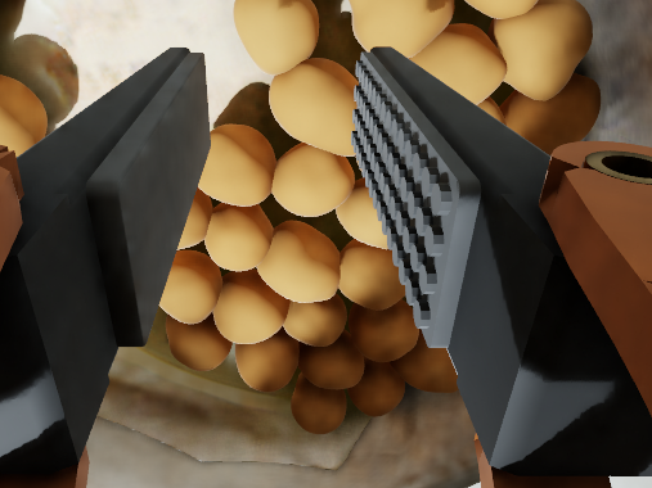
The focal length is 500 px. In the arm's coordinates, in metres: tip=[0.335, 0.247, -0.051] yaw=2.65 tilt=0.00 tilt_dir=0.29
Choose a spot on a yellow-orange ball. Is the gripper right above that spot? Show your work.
Yellow-orange ball: at (283, 43)
Going straight down, the gripper lands at: (280, 57)
Gap right in the picture ≈ 0.001 m
Gap up in the picture ≈ 0.004 m
Picture right, in the arm's axes = (cos(yaw), sin(yaw)) = (cos(2.65), sin(2.65)) = (-0.882, 0.472)
Picture up, in the arm's axes = (-sin(yaw), cos(yaw)) = (-0.472, -0.882)
Move = gap right × picture right + gap up × picture up = 0.001 × (-0.882, 0.472) + 0.004 × (-0.472, -0.882) = (-0.003, -0.003) m
Goal = tip + move = (0.335, 0.247) + (-0.003, -0.003) = (0.332, 0.244) m
Distance to move = √((-0.003)² + (-0.003)²) = 0.004 m
Lined up (within 0.02 m)? 0.004 < 0.02, so yes
